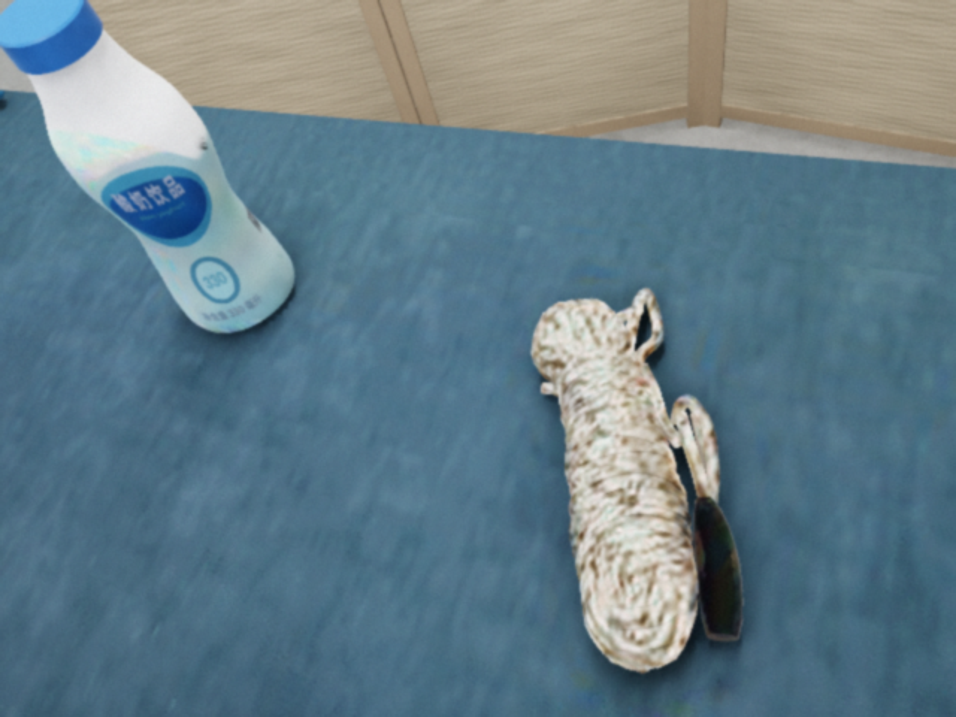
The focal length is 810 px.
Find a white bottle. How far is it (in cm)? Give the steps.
Location: (191, 221)
Edges: (68, 65), (273, 312)
Size in the image = √((273 − 68)² + (312 − 65)²) = 321 px
Physical size ≈ 16.1 cm
Depth = focal length × physical size / size in the image = 810 × 16.1 / 321 = 40.6 cm
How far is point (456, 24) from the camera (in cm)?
127.7
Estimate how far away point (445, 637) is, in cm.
34.8
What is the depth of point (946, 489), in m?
0.34
